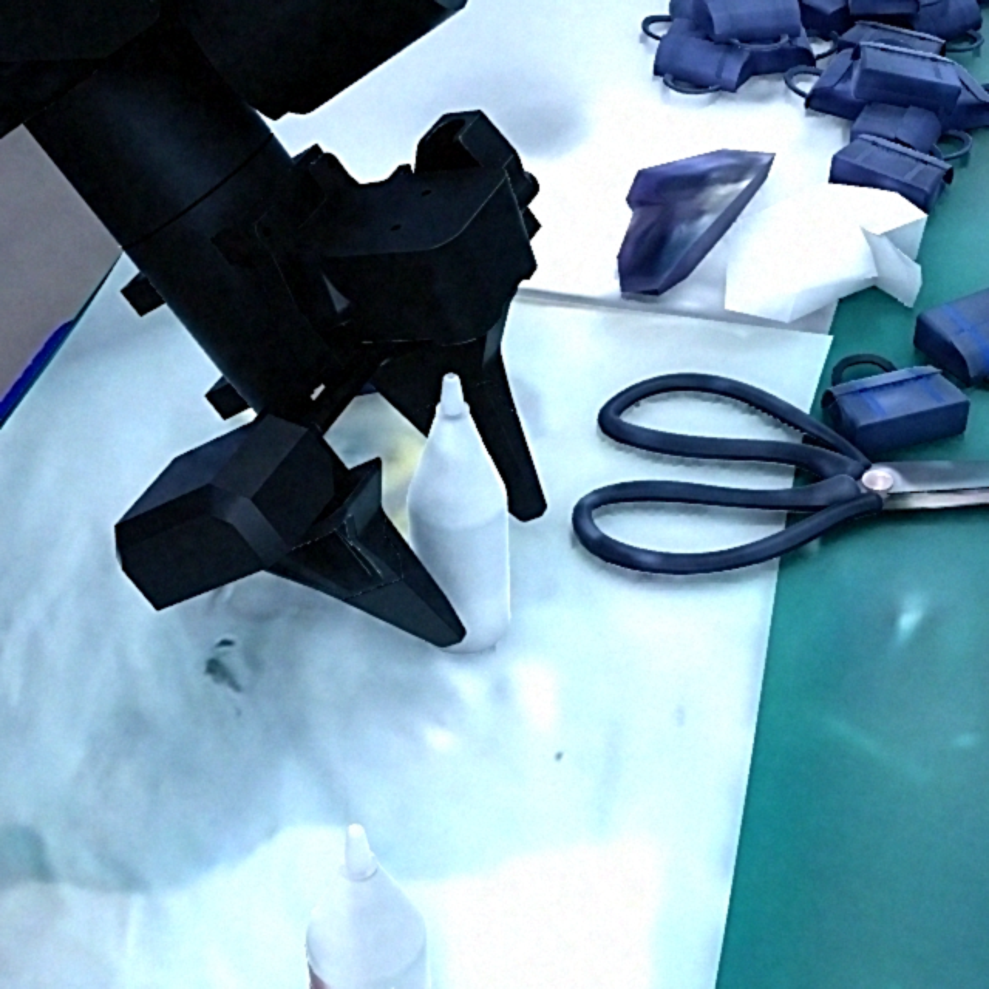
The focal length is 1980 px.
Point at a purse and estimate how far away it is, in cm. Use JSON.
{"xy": [869, 425], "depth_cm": 70.9}
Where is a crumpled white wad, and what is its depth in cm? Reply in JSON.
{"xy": [784, 263], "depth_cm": 79.0}
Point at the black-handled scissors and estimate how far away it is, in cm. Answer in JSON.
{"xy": [892, 487], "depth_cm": 69.5}
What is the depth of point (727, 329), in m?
0.780
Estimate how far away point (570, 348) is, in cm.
77.3
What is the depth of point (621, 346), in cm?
77.3
